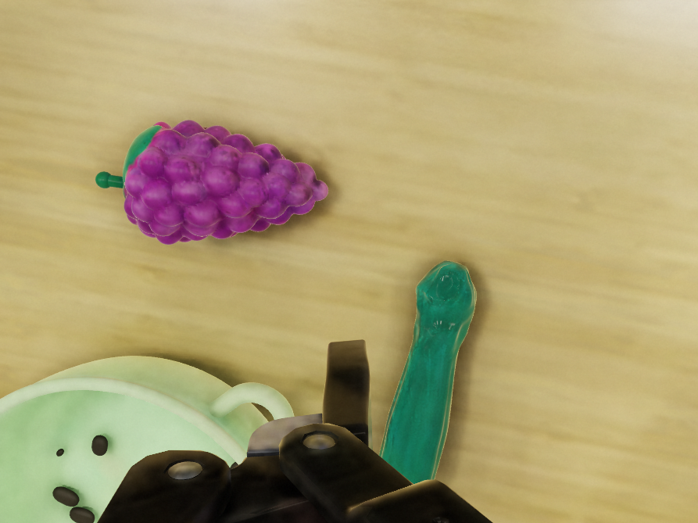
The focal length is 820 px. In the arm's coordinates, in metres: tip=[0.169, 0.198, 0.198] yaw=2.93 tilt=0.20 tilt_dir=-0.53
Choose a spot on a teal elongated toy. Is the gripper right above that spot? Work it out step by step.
Teal elongated toy: at (423, 446)
Where the gripper would land: (531, 210)
Offset right in the image ~ -0.040 m
Offset up in the image ~ -0.095 m
Image right, in the arm's axes = (cos(yaw), sin(yaw)) = (cos(2.93), sin(2.93)) = (-0.978, 0.210)
Image up, in the arm's axes = (-sin(yaw), cos(yaw)) = (-0.210, -0.978)
Move = offset right * image right + offset up * image up = -0.040 * (-0.978, 0.210) + (-0.095) * (-0.210, -0.978) = (0.059, 0.085) m
New position = tip + move = (0.169, 0.198) + (0.059, 0.085) = (0.228, 0.283) m
Distance to move = sqrt(0.059**2 + 0.085**2) = 0.103 m
Lined up (within 0.02 m)? 0.103 >= 0.02, so no
